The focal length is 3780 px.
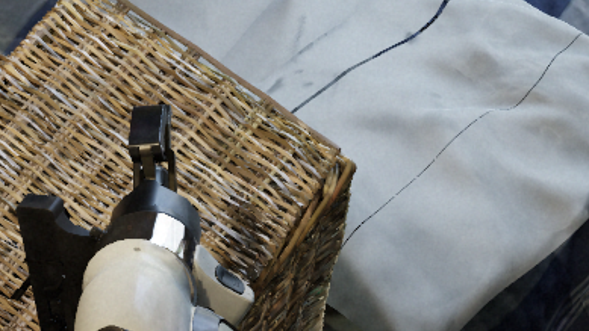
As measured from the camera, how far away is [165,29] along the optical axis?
135.31 inches

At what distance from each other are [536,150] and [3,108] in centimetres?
63.4

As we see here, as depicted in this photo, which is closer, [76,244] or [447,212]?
[76,244]

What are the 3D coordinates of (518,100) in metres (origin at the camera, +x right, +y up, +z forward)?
(0.227, 0.066, 3.831)

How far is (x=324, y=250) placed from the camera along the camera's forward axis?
3.47 metres

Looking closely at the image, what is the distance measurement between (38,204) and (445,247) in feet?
2.70

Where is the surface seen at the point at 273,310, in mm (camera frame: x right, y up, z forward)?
(-19, -132, 3422)

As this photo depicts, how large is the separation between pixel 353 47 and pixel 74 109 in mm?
546

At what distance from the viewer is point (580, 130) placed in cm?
381.9

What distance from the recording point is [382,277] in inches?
144.90

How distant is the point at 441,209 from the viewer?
12.288 feet

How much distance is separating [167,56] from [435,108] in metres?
0.47

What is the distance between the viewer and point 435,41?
388.5cm

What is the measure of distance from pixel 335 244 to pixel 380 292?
217mm

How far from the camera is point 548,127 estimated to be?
3815 mm

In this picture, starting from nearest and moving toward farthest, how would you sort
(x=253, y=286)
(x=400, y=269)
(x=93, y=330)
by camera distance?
(x=93, y=330), (x=253, y=286), (x=400, y=269)

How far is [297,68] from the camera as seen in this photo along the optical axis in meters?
3.85

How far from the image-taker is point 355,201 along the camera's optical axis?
146.79 inches

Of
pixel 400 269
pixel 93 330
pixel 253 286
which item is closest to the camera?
pixel 93 330

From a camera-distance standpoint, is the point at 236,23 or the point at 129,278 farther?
the point at 236,23

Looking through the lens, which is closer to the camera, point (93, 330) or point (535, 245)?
point (93, 330)

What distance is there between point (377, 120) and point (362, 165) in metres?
0.06

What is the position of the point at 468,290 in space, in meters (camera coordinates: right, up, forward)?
(0.171, -0.123, 3.708)
